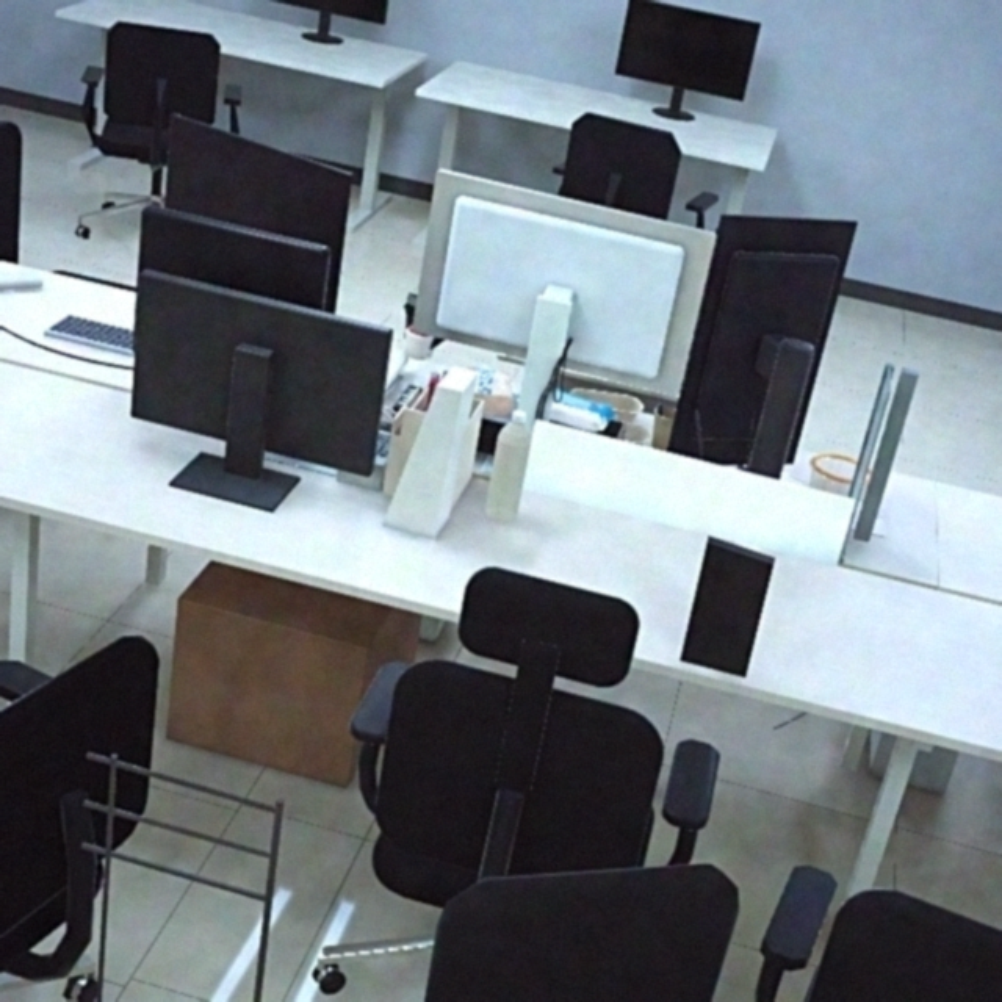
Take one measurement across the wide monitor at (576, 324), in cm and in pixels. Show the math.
True size ≈ 64.8 cm
Opposite edges: (418, 288), (690, 351)
Size in the image = √((690 - 418)² + (351 - 288)²) = 279 px
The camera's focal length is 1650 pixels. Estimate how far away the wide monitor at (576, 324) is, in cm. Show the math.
Distance = focal length × true size / size in the image = 1650 × 64.8 / 279 = 383.2 cm
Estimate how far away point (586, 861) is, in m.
2.763
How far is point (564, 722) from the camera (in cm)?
266.0
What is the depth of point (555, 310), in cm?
363.9
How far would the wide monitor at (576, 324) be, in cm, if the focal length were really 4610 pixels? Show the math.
Distance = focal length × true size / size in the image = 4610 × 64.8 / 279 = 1070.7 cm
